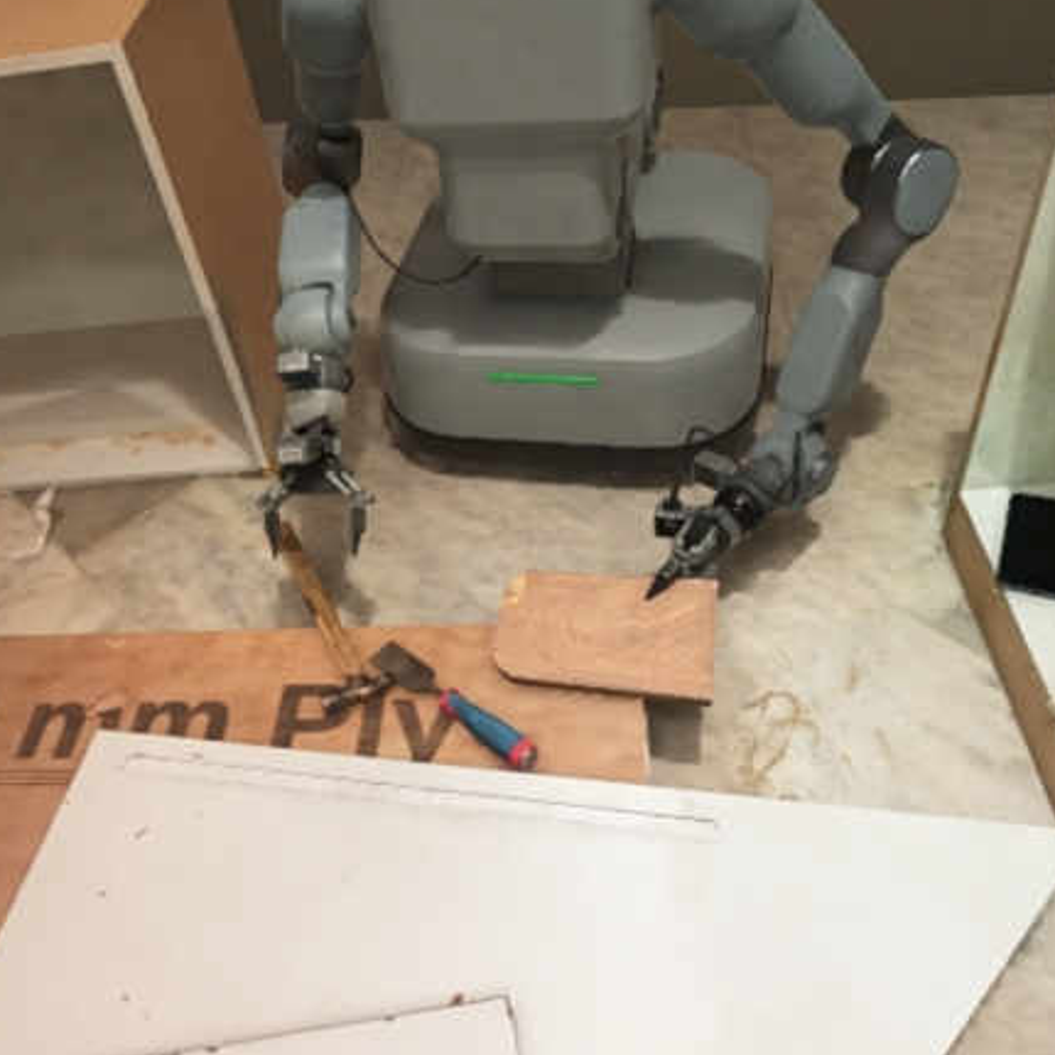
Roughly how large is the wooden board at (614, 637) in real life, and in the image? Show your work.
Physical size: about 25.1 cm
Edge pixels: (495, 630), (713, 643)
Size in the image = sqrt((713 - 495)^2 + (643 - 630)^2) = 218 px
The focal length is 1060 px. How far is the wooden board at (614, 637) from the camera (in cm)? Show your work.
Distance = focal length * physical size / size in the image = 1060 * 25.1 / 218 = 122.0 cm
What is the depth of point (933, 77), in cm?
221.4
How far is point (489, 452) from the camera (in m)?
1.615
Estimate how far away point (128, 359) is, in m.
2.046
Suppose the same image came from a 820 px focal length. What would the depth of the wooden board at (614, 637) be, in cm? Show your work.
Distance = focal length * physical size / size in the image = 820 * 25.1 / 218 = 94.4 cm
